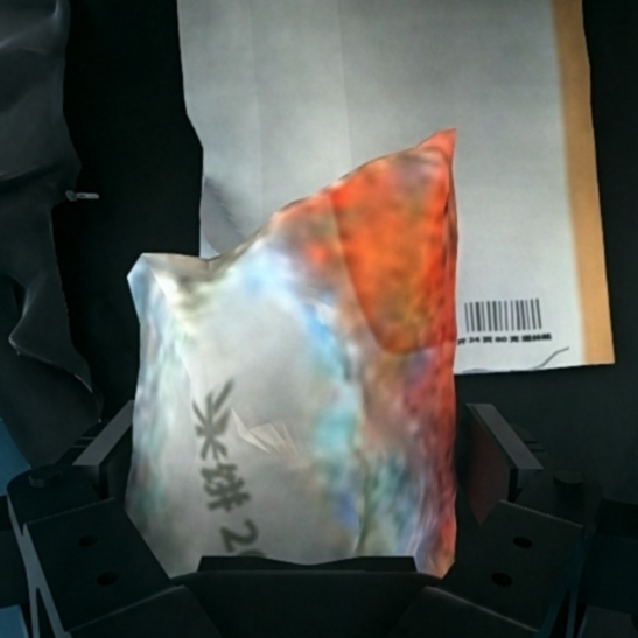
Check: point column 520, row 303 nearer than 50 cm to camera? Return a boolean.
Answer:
true
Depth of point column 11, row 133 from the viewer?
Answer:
22 cm
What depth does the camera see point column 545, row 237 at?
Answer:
20 cm
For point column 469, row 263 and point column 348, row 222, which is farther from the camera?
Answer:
point column 469, row 263
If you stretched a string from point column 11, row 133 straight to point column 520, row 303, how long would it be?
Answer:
20 cm
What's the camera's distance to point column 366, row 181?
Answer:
12 cm
